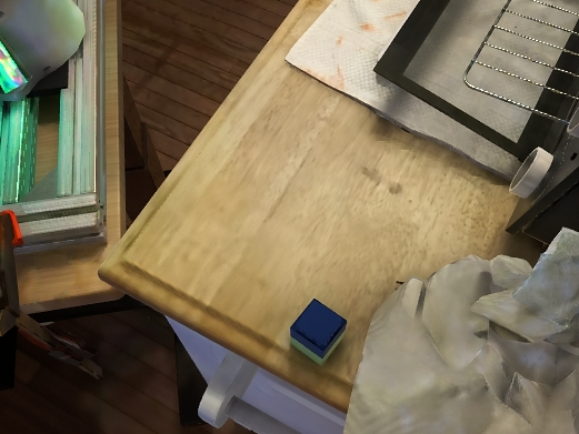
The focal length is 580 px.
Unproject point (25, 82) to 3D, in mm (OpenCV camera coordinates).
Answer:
(-269, -137, 595)

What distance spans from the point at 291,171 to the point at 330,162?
1.53 inches

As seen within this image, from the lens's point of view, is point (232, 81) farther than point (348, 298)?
Yes

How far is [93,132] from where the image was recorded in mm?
596

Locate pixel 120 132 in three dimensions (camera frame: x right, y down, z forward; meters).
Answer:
(-0.189, -0.094, 0.654)

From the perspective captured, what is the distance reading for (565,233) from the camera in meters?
0.386

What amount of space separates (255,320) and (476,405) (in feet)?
0.606

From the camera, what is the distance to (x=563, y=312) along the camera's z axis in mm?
421

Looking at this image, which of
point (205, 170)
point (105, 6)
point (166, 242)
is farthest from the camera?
point (105, 6)

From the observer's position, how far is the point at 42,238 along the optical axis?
55.0 cm

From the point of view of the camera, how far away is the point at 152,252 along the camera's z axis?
52.1cm

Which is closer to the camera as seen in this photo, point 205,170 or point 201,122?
point 205,170

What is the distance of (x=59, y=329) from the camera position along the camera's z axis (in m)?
0.562

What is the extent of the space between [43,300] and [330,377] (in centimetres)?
28.5

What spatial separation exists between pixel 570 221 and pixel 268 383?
0.384 meters

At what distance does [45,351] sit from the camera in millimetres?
1387

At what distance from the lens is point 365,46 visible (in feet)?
2.043

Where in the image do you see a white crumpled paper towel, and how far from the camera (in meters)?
(513, 403), 0.430 meters
